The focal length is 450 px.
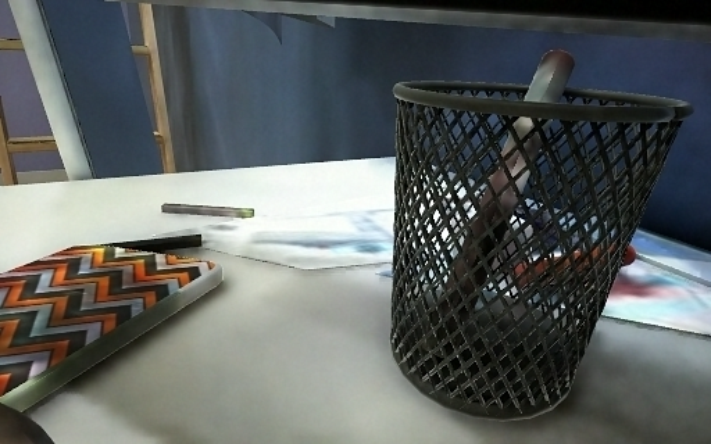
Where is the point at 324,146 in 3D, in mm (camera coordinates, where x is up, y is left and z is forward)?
(122, 50, 728)

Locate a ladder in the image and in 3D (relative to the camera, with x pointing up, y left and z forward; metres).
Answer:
[149,27], at (0.561, 0.593, 1.303)

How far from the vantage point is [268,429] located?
0.138 m

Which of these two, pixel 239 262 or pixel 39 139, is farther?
pixel 39 139

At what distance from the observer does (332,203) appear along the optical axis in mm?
347

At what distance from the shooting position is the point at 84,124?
0.393 m

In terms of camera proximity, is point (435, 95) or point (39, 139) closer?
point (435, 95)

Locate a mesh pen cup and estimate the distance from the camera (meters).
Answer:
(504,361), 0.167 meters

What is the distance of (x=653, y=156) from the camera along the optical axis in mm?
116

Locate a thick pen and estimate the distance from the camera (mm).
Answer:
(554, 64), 179 mm

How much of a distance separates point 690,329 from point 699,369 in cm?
2.9

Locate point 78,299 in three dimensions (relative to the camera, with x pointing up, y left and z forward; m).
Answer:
(-0.032, 0.113, 0.186)

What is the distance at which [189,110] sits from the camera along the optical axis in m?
1.584

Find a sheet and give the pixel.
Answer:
(289, 242)

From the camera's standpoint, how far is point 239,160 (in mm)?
1144

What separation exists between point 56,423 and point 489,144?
14.9 centimetres

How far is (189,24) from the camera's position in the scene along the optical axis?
1.410 meters

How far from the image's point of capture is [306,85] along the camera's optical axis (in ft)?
2.476

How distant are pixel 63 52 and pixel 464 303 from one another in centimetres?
40.2

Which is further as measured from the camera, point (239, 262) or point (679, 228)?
point (679, 228)

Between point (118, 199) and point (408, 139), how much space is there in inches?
10.97
